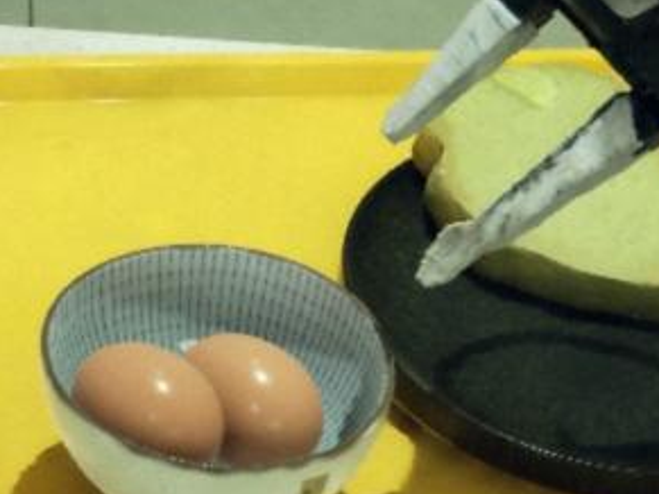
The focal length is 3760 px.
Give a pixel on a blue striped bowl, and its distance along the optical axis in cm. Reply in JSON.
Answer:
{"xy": [155, 483], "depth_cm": 119.0}

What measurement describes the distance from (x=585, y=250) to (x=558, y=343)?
36 mm

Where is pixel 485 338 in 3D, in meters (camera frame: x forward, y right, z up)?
(1.345, 0.056, -0.033)

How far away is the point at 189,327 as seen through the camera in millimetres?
1282

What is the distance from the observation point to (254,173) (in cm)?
141.9

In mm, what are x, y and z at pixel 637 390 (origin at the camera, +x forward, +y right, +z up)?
(1333, 109, -51)

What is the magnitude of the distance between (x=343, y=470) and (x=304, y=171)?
240 mm

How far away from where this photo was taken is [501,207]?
1193 millimetres

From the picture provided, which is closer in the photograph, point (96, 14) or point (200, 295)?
point (200, 295)

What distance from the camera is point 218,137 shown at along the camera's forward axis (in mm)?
1435

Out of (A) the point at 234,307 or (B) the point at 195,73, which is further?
(B) the point at 195,73

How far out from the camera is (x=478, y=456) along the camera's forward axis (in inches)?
50.86

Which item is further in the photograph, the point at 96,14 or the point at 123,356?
the point at 96,14

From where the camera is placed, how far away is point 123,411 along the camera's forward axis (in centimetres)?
120.3

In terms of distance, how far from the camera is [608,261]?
135.7 centimetres

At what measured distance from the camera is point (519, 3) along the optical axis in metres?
1.195

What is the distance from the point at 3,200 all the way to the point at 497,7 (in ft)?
0.862

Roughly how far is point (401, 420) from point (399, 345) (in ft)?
0.093
